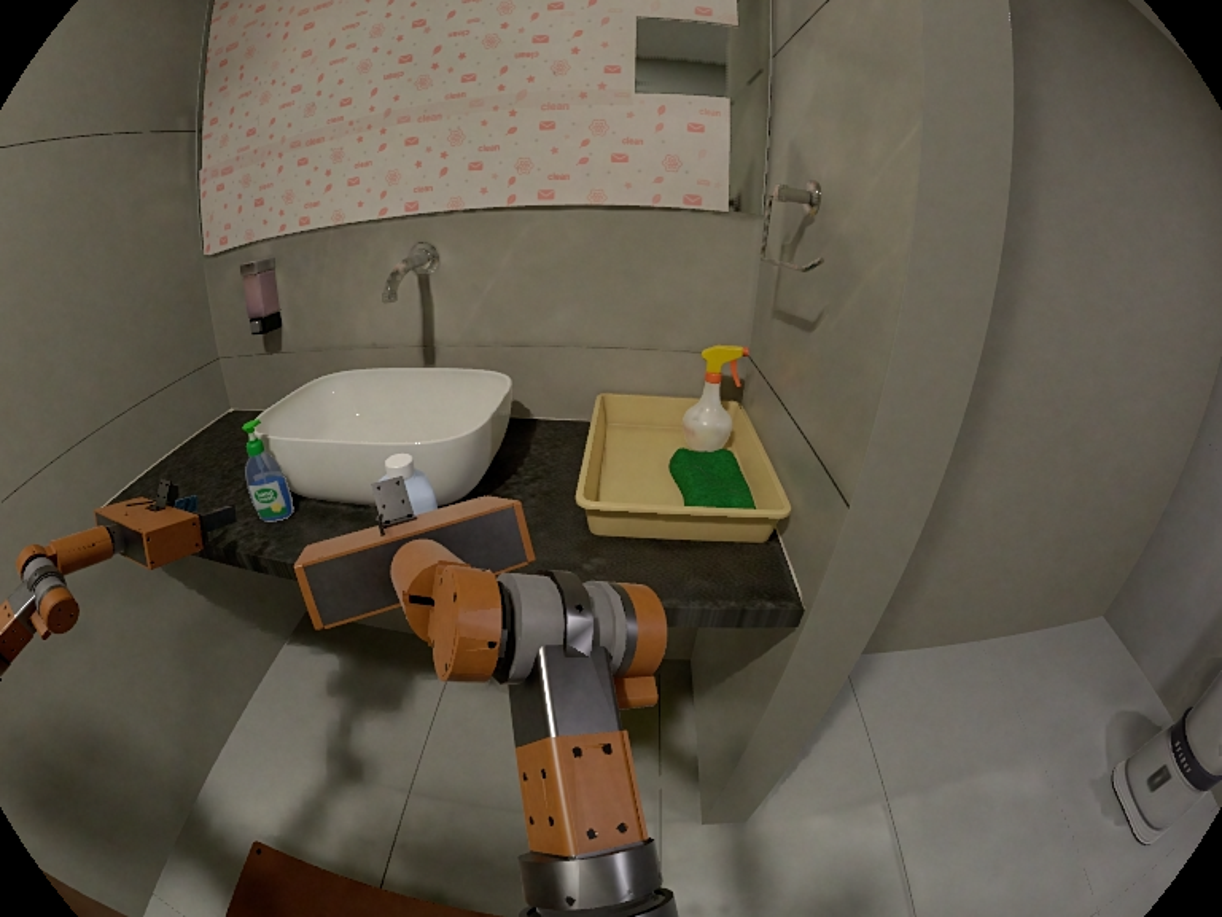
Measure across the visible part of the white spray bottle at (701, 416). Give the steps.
Physical span: about 8.7 cm
Edge pixels: (684, 416), (730, 416)
Span in the image = 730 - 684 = 46 px
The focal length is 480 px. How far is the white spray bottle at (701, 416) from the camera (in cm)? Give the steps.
Depth = focal length * physical span / span in the image = 480 * 8.7 / 46 = 90.8 cm
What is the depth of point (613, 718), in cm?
16.1
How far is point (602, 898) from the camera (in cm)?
10.9
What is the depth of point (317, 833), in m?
0.77
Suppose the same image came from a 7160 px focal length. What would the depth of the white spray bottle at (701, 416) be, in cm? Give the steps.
Depth = focal length * physical span / span in the image = 7160 * 8.7 / 46 = 1354.2 cm
